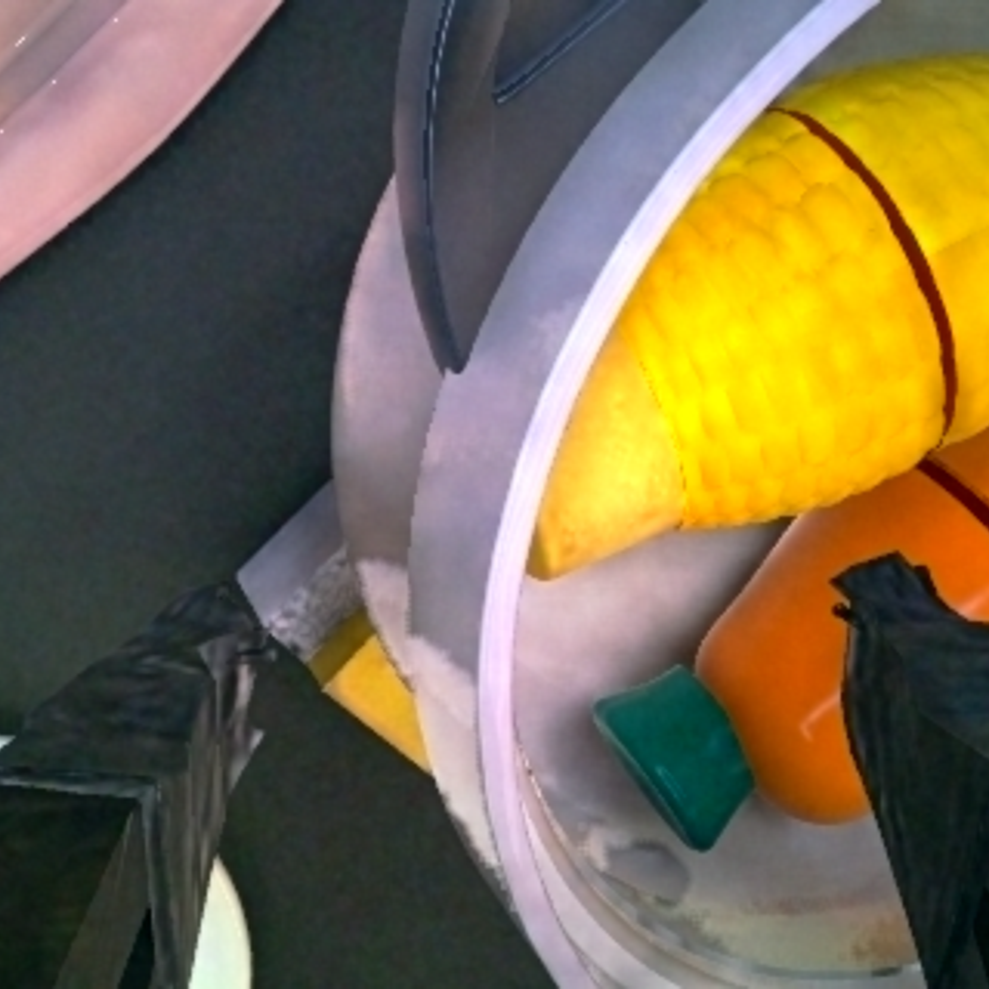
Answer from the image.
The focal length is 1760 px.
**Question:** If the hand keeps moving straight where it points, how far until the fingertips are level with the surface at (264, 258)? Roughly is fine.
**Answer:** Roughly 13 centimeters.

**Question:** Could you tell me how far to the left or right the surface at (264, 258) is from the fingers? Roughly is fine.
**Answer:** Left by 4 centimeters.

**Question:** Estimate depth: the surface at (471, 288). Roughly is fine.
**Answer:** Roughly 13 centimeters.

